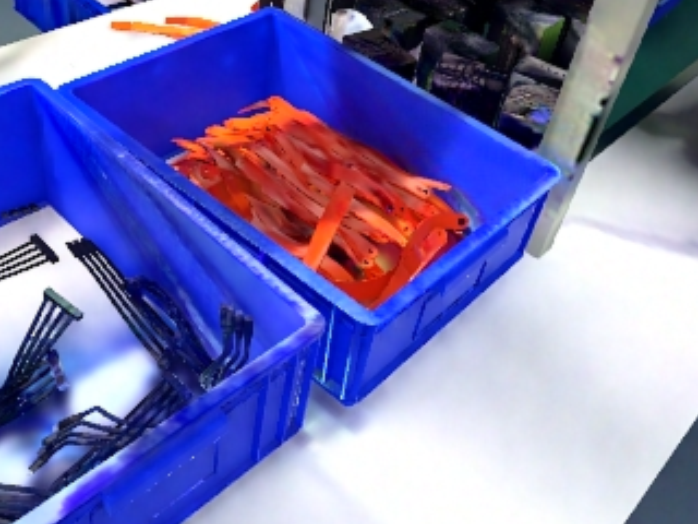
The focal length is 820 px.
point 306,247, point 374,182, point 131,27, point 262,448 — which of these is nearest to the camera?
point 262,448

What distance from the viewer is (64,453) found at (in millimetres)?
824

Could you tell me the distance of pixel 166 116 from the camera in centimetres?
113.8

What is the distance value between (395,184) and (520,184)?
0.539 feet

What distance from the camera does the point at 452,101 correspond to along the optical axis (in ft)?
3.932

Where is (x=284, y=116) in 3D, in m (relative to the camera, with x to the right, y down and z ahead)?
(-0.092, -0.209, 1.180)

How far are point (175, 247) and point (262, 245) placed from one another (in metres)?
0.103

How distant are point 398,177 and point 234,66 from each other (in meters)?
0.300

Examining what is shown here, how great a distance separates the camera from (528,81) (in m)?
1.208

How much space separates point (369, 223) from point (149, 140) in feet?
1.119

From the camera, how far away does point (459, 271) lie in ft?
2.902

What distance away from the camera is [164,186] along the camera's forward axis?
2.820 ft

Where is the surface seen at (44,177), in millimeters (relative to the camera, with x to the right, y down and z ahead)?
(-380, -106, 1040)

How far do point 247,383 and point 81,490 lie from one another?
0.154 m

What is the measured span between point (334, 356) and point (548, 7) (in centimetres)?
83.4

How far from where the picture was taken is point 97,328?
3.072ft

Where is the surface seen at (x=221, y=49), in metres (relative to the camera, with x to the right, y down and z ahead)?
(-0.178, -0.298, 1.150)

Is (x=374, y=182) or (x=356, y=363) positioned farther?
(x=374, y=182)

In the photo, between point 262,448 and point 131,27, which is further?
point 131,27

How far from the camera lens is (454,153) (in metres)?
1.089

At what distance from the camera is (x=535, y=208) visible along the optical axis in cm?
104.3

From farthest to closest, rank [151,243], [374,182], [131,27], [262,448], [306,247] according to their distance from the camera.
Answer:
[131,27]
[374,182]
[306,247]
[151,243]
[262,448]

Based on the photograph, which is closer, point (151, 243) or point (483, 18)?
point (151, 243)
